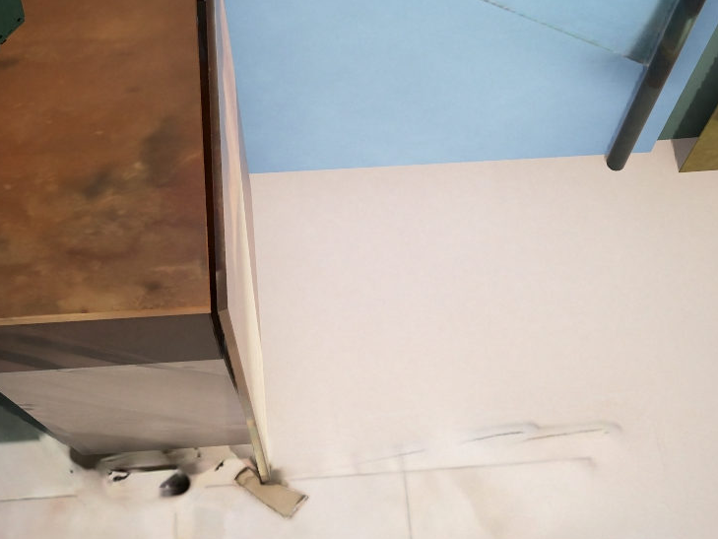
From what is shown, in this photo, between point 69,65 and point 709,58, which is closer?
point 69,65

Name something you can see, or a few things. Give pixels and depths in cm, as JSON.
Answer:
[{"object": "beige rectangular slab", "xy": [287, 499], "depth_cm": 180.4}]

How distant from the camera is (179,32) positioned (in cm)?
128.7

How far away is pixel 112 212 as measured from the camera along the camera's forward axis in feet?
3.90

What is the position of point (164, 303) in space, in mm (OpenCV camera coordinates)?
(-207, 37, 1145)

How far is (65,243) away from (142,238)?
3.27 inches

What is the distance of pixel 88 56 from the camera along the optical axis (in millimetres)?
1271

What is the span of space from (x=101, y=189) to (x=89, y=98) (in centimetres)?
12.3

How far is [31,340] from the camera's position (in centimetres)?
120.6

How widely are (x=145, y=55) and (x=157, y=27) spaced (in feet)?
0.14

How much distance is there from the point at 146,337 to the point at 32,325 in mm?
126

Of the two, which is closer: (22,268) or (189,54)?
(22,268)

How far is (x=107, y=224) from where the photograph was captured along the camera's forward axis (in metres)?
1.18

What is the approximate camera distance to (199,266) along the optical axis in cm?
116.4

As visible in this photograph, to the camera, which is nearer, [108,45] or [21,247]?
[21,247]

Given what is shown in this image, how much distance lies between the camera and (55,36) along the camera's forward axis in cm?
128.1

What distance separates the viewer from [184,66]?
4.157 feet

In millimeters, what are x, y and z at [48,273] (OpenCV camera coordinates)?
(-334, 4, 1157)
